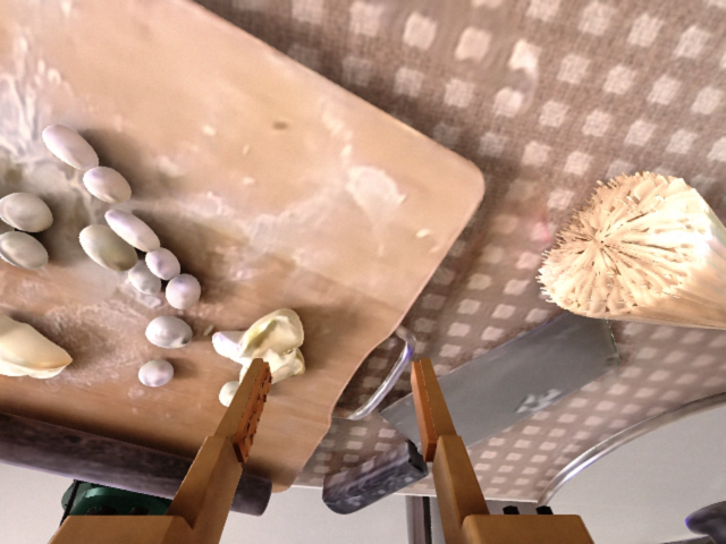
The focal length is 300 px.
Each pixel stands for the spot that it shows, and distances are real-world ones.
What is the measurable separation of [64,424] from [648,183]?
381 mm

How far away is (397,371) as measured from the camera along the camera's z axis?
204 millimetres

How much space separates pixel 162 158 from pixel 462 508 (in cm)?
16.8

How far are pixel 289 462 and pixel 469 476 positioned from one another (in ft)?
0.654

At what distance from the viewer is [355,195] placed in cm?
14.1

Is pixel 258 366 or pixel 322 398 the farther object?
pixel 322 398

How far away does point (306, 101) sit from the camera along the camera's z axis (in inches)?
4.84

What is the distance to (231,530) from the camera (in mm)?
1239

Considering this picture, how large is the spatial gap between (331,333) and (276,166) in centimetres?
9.8

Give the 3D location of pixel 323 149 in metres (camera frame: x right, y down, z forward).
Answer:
(-0.017, -0.055, 0.131)

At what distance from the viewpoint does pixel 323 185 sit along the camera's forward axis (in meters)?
0.139

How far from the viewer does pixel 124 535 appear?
6.6 centimetres

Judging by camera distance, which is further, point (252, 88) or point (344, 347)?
point (344, 347)

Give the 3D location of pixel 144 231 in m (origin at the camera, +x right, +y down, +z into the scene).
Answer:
(-0.098, -0.018, 0.133)

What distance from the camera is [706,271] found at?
12.0 centimetres

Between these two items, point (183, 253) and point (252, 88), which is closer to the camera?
point (252, 88)

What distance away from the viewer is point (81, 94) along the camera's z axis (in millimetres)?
119
